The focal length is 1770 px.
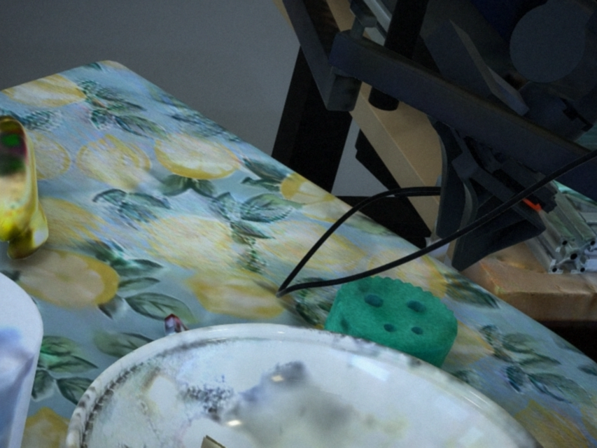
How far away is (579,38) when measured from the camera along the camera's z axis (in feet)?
3.999

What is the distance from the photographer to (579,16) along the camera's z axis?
1222 millimetres

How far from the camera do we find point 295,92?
2549mm

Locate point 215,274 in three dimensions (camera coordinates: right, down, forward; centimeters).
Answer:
(-6.6, 3.9, 139.5)

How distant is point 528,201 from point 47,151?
412mm

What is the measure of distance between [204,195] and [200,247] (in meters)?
0.082

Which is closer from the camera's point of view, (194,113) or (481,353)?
(481,353)

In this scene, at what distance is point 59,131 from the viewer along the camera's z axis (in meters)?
1.527

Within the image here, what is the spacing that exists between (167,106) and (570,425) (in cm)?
49.9

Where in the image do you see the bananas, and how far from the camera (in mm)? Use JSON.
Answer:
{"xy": [10, 150], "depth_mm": 1374}

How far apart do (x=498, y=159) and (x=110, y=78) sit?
479 millimetres

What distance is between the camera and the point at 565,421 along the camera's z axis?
133.9 cm

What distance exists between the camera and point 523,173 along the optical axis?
1304 mm

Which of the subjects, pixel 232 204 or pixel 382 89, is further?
pixel 232 204

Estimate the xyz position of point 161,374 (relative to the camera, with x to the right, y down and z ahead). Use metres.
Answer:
(-0.091, 0.100, 1.176)

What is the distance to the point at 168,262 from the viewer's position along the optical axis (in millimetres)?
1394

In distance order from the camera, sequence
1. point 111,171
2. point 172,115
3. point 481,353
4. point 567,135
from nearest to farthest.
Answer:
point 567,135, point 481,353, point 111,171, point 172,115

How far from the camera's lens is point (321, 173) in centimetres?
259.5
